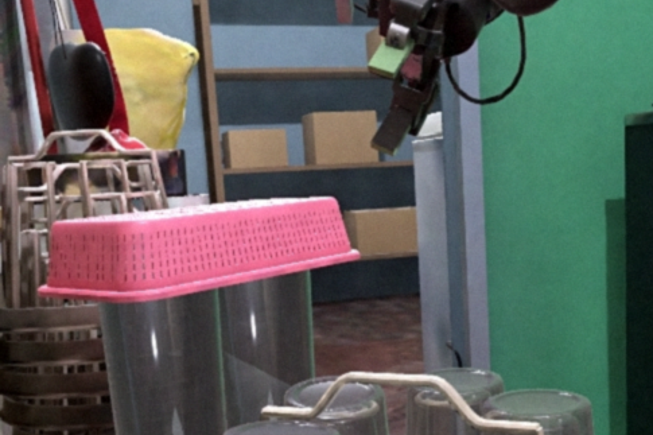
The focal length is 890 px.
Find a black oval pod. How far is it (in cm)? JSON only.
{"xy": [73, 65], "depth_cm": 119.7}
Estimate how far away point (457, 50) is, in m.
0.806
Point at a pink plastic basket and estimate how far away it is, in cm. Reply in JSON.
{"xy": [80, 251], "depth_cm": 62.4}
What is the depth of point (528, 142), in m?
1.695
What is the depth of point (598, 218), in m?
1.770
